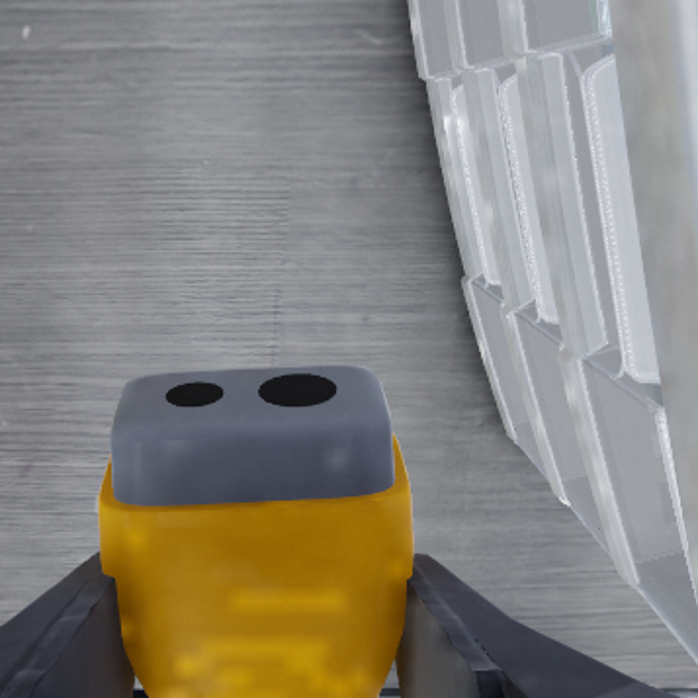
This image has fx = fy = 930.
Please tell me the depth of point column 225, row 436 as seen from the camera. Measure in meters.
Point column 225, row 436 sits about 0.116 m away.
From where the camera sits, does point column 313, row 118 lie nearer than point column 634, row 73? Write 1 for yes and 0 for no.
0
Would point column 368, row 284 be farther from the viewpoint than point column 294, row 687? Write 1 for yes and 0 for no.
1
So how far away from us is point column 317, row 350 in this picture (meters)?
Roughly 0.396 m from the viewpoint.
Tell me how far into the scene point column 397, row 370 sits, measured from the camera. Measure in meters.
The depth is 0.402 m.
